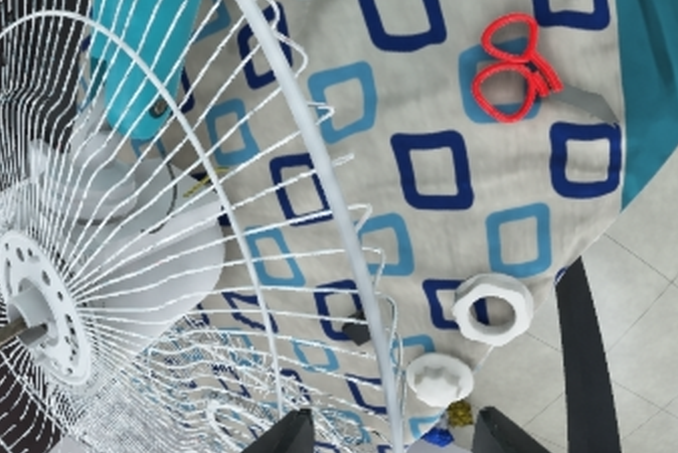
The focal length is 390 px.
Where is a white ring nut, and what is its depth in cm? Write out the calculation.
Position in the image: (459, 303)
Opposite edges: (453, 309), (533, 309)
Size in the image = 533 − 453 = 80 px
Physical size ≈ 5.5 cm
Distance from the camera = focal length × physical size / size in the image = 390 × 5.5 / 80 = 26.8 cm
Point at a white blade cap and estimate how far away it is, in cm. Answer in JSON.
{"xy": [429, 369], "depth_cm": 30.1}
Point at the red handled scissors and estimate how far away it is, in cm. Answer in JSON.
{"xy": [600, 105], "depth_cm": 17.4}
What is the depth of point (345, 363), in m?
0.339
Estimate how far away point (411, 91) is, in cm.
20.6
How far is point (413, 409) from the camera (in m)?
0.349
